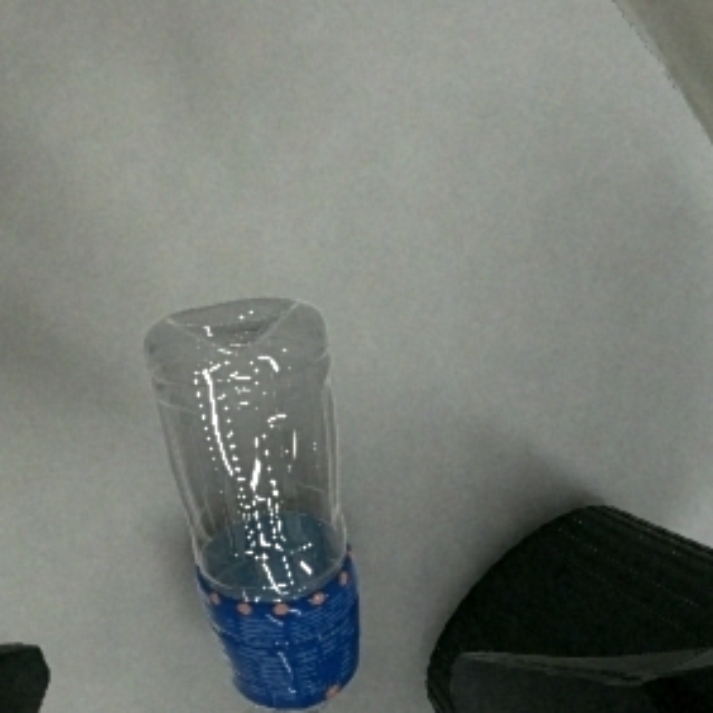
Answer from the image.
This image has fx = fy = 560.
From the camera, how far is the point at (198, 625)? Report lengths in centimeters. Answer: 24.8 cm
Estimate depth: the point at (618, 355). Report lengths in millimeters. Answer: 319 mm
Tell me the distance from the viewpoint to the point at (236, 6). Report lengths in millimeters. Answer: 190 mm
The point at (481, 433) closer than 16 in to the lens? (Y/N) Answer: Y
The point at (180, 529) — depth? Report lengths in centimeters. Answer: 23.2 cm
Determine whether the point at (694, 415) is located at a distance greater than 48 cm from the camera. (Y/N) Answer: N
